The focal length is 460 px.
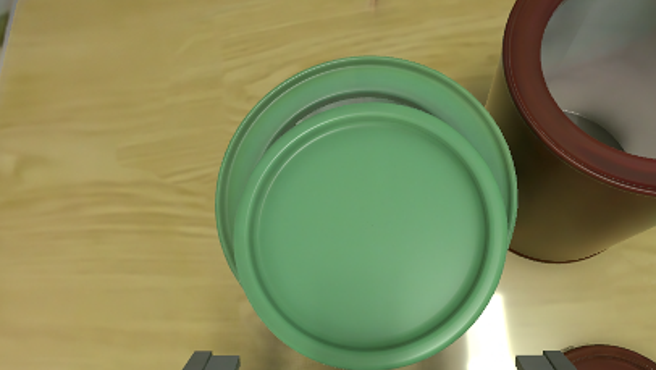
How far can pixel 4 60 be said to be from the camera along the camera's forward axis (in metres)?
0.40

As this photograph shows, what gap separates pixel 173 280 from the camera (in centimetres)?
30.8

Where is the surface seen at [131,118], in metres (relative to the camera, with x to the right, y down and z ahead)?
(-0.146, -0.049, 0.354)

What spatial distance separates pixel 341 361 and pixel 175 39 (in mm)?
313

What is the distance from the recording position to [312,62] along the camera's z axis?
0.34 metres

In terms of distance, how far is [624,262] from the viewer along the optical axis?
0.26 meters

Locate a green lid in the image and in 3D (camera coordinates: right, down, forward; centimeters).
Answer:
[422, 252], at (3.0, 2.1, 14.3)

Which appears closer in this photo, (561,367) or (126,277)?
(561,367)

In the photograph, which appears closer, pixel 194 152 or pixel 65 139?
pixel 194 152

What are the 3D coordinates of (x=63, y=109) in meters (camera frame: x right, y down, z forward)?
(-0.204, -0.058, 0.368)

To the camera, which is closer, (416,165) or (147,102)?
(416,165)

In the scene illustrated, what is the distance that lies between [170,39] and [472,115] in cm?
28.8

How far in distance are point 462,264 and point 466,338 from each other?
0.14 metres

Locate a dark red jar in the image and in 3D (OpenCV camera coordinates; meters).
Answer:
(611,47), at (0.143, -0.069, 0.227)

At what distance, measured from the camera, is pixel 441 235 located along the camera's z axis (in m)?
0.14

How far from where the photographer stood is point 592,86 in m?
0.26

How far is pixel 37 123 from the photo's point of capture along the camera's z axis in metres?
0.37

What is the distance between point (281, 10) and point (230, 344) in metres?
0.25

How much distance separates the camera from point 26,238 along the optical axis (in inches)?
13.31
